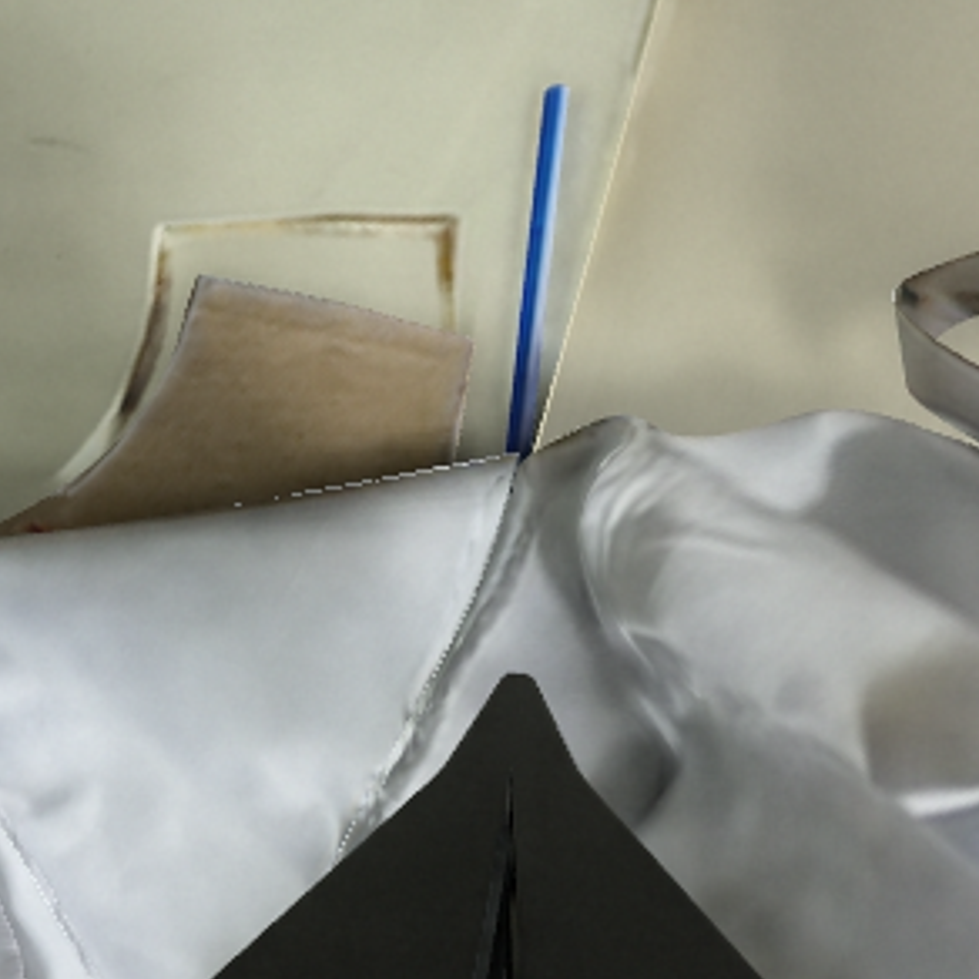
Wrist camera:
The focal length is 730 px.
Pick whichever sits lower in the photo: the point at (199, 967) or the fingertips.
the point at (199, 967)
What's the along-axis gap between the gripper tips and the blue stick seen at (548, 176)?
approximately 4.1 inches
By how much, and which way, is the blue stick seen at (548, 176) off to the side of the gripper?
0.2 inches to the right
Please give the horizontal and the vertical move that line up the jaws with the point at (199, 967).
2.7 inches to the left, 3.1 inches down
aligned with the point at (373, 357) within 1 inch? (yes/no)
no
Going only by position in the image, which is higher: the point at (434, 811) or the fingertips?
the fingertips
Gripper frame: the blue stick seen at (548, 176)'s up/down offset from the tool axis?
2.9 inches up
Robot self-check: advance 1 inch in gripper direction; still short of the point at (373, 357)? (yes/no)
yes
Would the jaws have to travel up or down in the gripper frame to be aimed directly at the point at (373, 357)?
up
